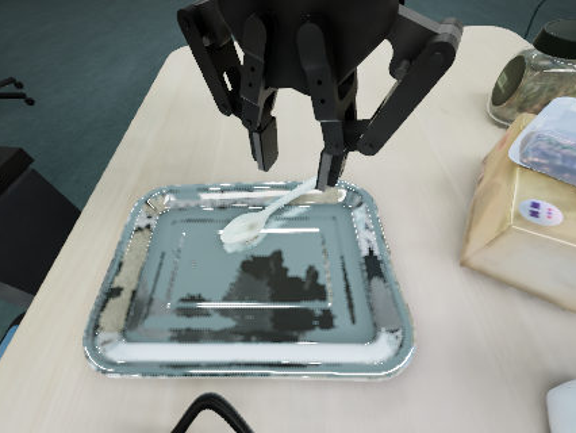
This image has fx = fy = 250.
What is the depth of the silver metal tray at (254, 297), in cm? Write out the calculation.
True span ≈ 25.6 cm
Edges: (104, 277), (400, 281)
Apparent span = √((400 − 104)² + (281 − 277)²) = 296 px
Depth = focal length × true span ÷ apparent span = 250 × 25.6 ÷ 296 = 21.6 cm
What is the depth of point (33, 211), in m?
0.36
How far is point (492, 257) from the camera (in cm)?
20.4
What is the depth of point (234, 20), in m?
0.12
